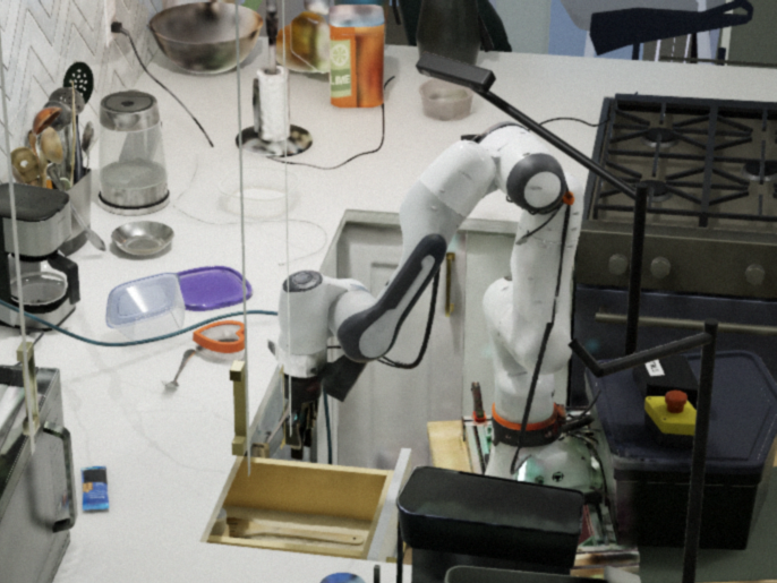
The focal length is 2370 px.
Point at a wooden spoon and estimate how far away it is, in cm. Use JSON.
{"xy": [51, 153], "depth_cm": 475.3}
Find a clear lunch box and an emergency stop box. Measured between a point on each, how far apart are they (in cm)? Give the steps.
Clear lunch box: pixel (137, 316), depth ~ 462.3 cm
Emergency stop box: pixel (677, 419), depth ~ 430.4 cm
Offset in the image plane ~ 102.8 cm
Depth offset = 462.3 - 430.4 = 31.9 cm
Total distance = sqrt(offset in the image plane**2 + depth offset**2) = sqrt(102.8**2 + 31.9**2) = 107.6 cm
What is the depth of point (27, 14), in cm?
490.9
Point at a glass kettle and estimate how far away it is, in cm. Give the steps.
Location: (121, 112)
Edges: (133, 89), (133, 207)
Size in the image = 207 - 89 = 118 px
True size ~ 25.4 cm
Depth = focal length * true size / size in the image = 2370 * 25.4 / 118 = 510.2 cm
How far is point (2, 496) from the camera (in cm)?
360.6
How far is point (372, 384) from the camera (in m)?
5.441
